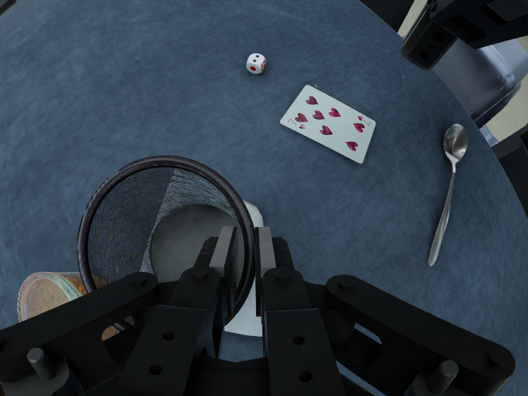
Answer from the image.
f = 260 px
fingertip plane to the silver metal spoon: 144 millimetres
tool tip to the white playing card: 184 millimetres
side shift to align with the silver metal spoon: Right by 242 millimetres
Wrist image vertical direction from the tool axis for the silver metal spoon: Up
